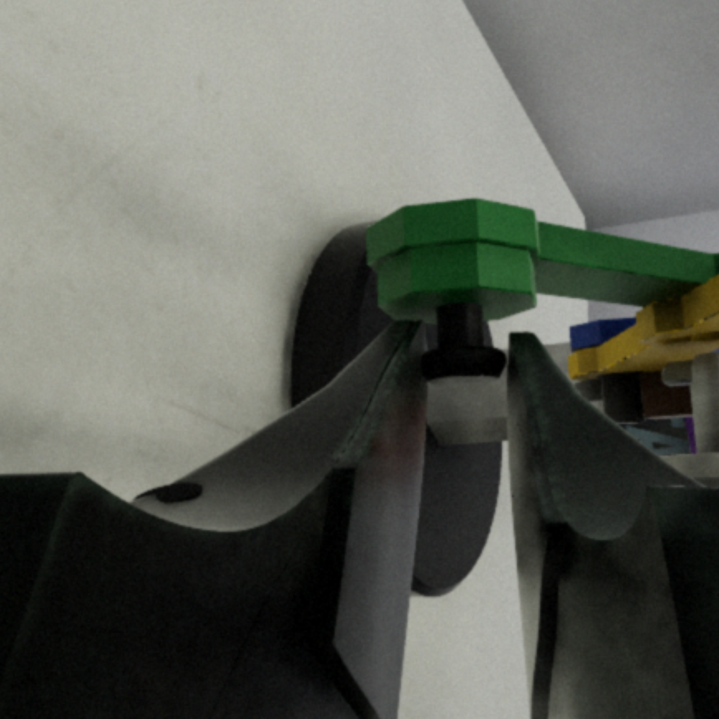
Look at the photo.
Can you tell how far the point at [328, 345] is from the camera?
36.8 centimeters
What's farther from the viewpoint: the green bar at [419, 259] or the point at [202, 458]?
the point at [202, 458]
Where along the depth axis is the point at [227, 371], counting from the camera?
34.5 centimeters
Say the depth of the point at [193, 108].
33.9 centimeters
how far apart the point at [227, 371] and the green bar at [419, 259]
21.7 centimeters
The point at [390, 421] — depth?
11.2 centimeters
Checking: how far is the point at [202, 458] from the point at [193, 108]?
13.4 centimeters
